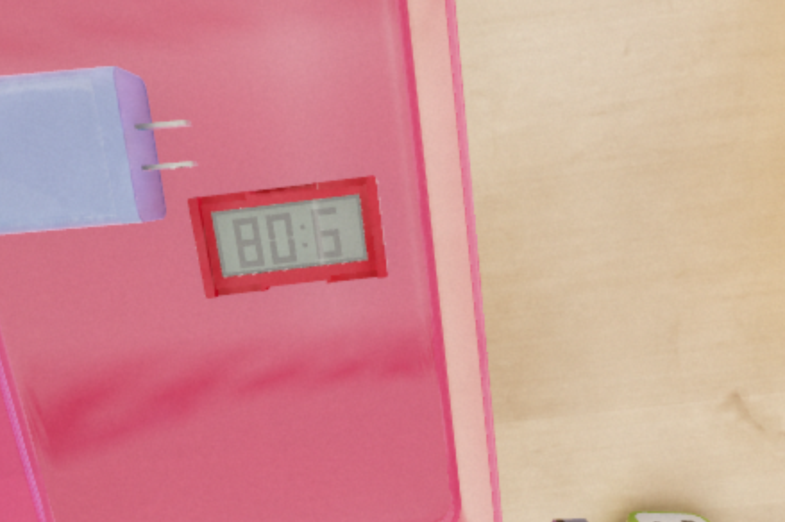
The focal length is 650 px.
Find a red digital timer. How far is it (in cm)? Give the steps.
Location: (269, 251)
Endpoints: (196, 249), (382, 226)
Apparent size = sqrt((382 - 196)^2 + (249 - 226)^2) = 187 px
Actual size: about 6.2 cm
Distance from the camera = focal length * actual size / apparent size = 650 * 6.2 / 187 = 21.6 cm
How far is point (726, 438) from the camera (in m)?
0.254
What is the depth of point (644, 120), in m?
0.225
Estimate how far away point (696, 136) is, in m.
0.227
